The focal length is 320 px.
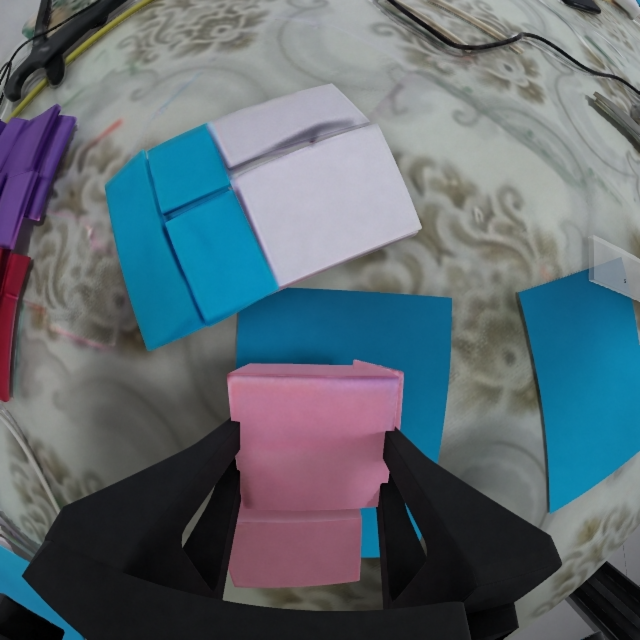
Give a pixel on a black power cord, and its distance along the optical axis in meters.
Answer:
(471, 48), 0.152 meters

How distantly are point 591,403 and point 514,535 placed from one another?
0.574 feet

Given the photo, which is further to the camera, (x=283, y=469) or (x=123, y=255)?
(x=123, y=255)

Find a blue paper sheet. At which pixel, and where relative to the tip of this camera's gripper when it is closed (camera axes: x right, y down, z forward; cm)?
(585, 410), offset (16.9, 1.8, 3.6)

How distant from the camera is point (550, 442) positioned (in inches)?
5.86

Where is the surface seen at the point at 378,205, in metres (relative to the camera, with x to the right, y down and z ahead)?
(0.028, -0.055, 0.146)

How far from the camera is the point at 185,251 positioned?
0.446ft

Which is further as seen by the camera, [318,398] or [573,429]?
[573,429]

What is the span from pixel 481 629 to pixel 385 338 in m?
0.128

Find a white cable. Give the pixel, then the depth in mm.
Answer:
(33, 461), 151 mm

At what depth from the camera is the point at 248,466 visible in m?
0.096

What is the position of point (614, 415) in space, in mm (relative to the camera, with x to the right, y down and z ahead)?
(200, 65, 147)

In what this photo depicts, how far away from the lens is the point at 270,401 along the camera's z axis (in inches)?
3.79

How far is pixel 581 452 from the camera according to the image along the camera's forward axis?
0.483 ft

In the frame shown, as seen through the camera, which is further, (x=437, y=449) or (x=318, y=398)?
(x=437, y=449)

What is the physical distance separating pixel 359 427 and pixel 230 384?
42mm

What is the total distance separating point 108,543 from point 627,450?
0.288 metres

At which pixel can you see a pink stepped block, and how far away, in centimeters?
(279, 539), 9.3 centimeters

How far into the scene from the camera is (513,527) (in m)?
0.043

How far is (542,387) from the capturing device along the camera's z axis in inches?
5.93

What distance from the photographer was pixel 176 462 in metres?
0.065
